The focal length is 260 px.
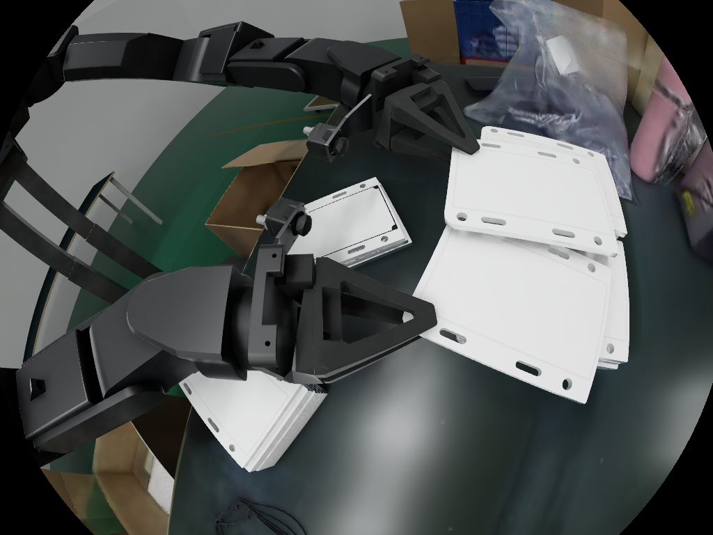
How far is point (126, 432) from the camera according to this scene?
1.781 feet

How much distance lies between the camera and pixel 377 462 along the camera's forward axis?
184 millimetres

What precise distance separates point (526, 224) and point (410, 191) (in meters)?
0.181

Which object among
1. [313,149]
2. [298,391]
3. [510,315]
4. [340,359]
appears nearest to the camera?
[340,359]

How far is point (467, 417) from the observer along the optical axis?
0.183m

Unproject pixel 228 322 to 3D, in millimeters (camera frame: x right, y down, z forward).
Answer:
(-70, 30, 127)

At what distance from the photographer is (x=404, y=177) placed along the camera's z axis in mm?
328

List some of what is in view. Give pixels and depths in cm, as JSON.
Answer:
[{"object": "pink bottle", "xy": [631, 167], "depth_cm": 22.3}, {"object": "white flat plate", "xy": [370, 211], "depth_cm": 29.2}]

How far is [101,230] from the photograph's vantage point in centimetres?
36.4

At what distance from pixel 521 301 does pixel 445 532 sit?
21.4cm

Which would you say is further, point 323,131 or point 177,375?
point 323,131

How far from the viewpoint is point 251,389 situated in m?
0.200

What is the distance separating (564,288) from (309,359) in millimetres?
173

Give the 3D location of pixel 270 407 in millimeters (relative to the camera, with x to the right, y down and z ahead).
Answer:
(-73, 118, 188)

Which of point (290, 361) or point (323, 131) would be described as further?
point (323, 131)

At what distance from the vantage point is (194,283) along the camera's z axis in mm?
130

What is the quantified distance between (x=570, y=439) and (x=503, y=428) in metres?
0.075

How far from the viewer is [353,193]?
1.030ft
